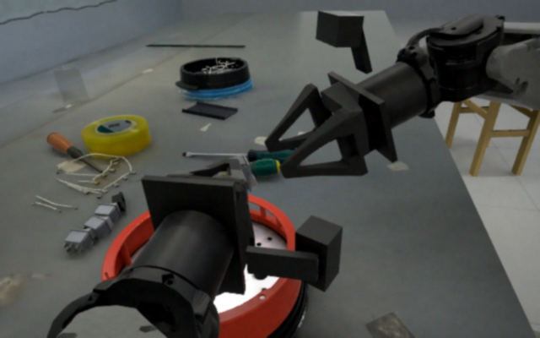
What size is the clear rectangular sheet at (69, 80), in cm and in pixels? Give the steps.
True span ≈ 12.2 cm
Edge pixels: (64, 65), (77, 104)
Span in the image = √((77 - 64)² + (104 - 65)²) = 41 px
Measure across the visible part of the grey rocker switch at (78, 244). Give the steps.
True span ≈ 3.5 cm
Edge pixels: (78, 229), (79, 254)
Span in the image = √((79 - 78)² + (254 - 229)²) = 25 px
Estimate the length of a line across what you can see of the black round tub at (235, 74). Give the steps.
True span ≈ 21.3 cm
Edge pixels: (180, 78), (250, 78)
Span in the image = 250 - 180 = 70 px
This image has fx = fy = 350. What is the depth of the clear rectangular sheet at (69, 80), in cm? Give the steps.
Depth = focal length × true span / span in the image = 350 × 12.2 / 41 = 104.1 cm
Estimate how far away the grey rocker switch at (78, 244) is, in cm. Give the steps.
Depth = focal length × true span / span in the image = 350 × 3.5 / 25 = 49.0 cm
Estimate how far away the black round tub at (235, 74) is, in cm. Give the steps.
Depth = focal length × true span / span in the image = 350 × 21.3 / 70 = 106.5 cm
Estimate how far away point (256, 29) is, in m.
2.119
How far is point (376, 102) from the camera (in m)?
0.297
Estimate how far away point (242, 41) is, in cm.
179.4
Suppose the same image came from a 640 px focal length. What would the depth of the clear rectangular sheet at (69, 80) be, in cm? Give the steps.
Depth = focal length × true span / span in the image = 640 × 12.2 / 41 = 190.4 cm
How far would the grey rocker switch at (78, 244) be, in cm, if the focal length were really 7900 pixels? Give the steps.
Depth = focal length × true span / span in the image = 7900 × 3.5 / 25 = 1106.0 cm
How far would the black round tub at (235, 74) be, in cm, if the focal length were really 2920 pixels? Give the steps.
Depth = focal length × true span / span in the image = 2920 × 21.3 / 70 = 888.5 cm
